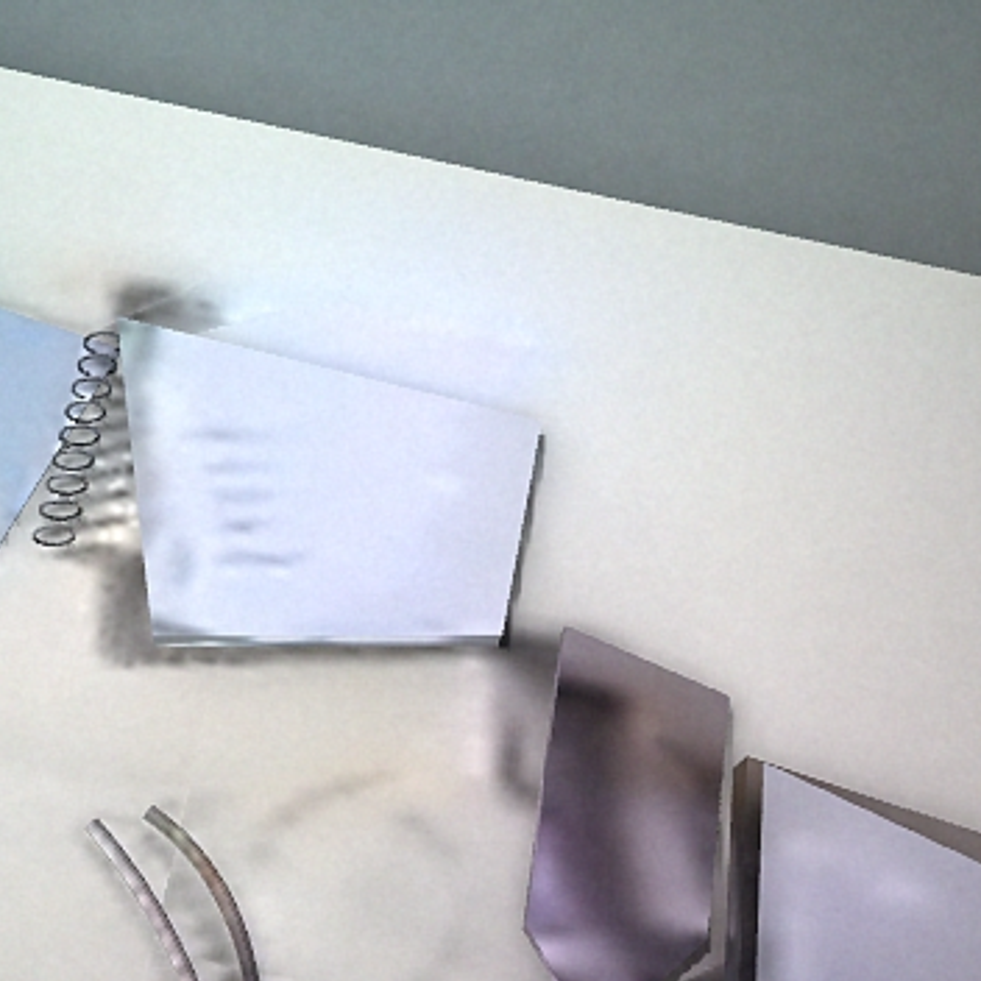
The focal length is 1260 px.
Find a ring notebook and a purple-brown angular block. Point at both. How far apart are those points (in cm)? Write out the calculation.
Ring notebook: pixel (352, 558), depth ~ 51.5 cm
Purple-brown angular block: pixel (595, 887), depth ~ 46.7 cm
Gap across the image ~ 15.2 cm
Depth gap = 51.5 - 46.7 = 4.8 cm
Straight-line distance = sqrt(gap across the image**2 + depth gap**2) = sqrt(15.2**2 + 4.8**2) = 15.9 cm
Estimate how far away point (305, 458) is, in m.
0.534
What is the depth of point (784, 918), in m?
0.457
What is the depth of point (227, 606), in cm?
50.0
